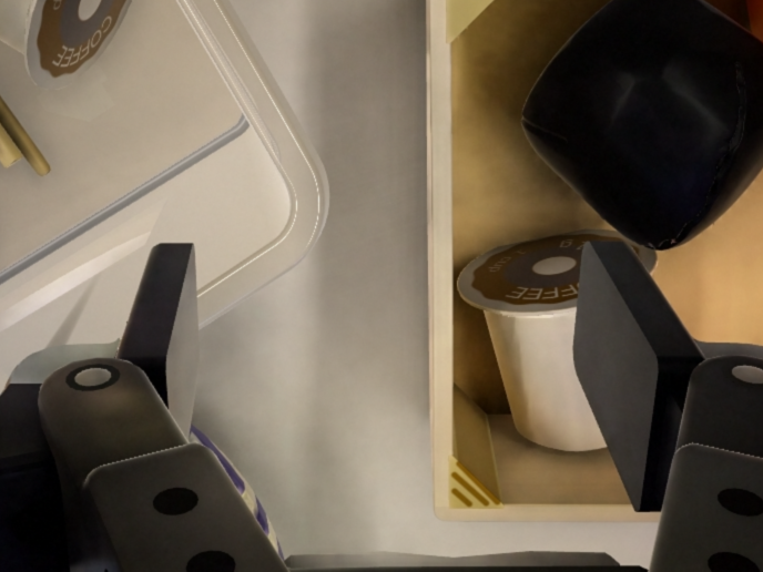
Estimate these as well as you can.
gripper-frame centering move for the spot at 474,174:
0.034 m right, then 0.026 m down.
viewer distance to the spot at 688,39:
0.235 m.
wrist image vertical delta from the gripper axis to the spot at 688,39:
0.022 m up.
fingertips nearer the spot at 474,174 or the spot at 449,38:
The spot at 449,38.
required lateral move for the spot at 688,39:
Right.
